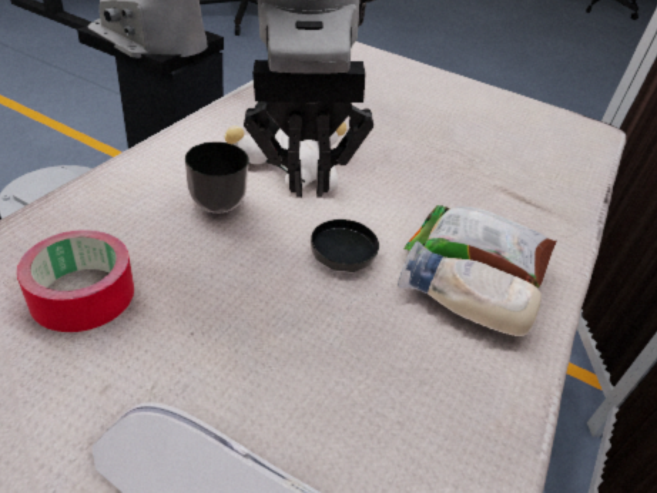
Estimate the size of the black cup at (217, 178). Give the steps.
Actual size ≈ 9.3 cm
Edge pixels: (217, 141), (217, 212)
Size in the image = 212 − 141 = 71 px
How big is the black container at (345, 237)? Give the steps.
Actual size ≈ 8.2 cm
Edge pixels: (311, 246), (379, 246)
Size in the image = 379 − 311 = 68 px
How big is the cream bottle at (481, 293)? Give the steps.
Actual size ≈ 11.1 cm
Edge pixels: (434, 274), (536, 316)
Size in the image = √((536 − 434)² + (316 − 274)²) = 110 px
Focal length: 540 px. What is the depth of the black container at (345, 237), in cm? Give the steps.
Depth = focal length × actual size ÷ size in the image = 540 × 8.2 ÷ 68 = 65.1 cm
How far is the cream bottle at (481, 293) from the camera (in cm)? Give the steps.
Depth = focal length × actual size ÷ size in the image = 540 × 11.1 ÷ 110 = 54.5 cm
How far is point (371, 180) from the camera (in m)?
0.79
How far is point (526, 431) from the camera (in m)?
0.50
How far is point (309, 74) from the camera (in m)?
0.43
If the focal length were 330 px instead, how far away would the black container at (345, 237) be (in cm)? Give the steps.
Depth = focal length × actual size ÷ size in the image = 330 × 8.2 ÷ 68 = 39.8 cm
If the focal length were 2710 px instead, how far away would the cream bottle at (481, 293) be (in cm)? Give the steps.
Depth = focal length × actual size ÷ size in the image = 2710 × 11.1 ÷ 110 = 273.5 cm
